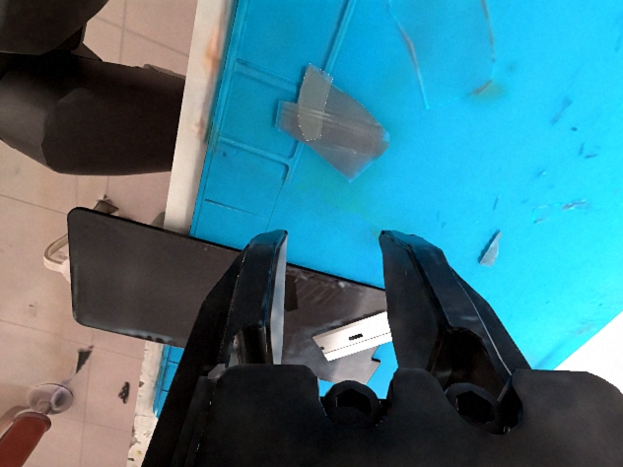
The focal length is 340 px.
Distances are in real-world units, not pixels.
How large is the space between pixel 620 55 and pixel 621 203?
0.06m

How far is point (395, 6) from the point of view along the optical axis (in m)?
0.10

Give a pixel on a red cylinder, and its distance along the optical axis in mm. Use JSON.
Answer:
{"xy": [26, 427], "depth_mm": 1347}

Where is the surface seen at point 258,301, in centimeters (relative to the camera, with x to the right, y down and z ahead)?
(-1.0, 1.2, 6.1)

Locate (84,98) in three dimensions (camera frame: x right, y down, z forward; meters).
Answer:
(-0.164, -0.098, 0.238)

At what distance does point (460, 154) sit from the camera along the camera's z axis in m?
0.12

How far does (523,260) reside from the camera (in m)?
0.15

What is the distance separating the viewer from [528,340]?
0.17m

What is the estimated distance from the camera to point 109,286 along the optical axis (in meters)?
0.15

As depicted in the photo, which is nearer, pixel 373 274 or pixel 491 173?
pixel 491 173

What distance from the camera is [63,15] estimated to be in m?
0.19

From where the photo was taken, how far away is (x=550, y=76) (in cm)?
11.0

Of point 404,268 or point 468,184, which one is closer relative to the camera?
point 404,268

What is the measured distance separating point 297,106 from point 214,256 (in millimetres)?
71

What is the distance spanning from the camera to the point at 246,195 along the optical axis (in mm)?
132

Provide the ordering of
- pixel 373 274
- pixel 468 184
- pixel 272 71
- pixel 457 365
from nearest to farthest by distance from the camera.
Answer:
pixel 457 365
pixel 272 71
pixel 468 184
pixel 373 274

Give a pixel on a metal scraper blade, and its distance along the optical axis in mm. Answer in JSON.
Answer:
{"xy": [336, 341], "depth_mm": 168}

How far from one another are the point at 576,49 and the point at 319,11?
0.08 metres

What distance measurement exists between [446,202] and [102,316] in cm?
16.7
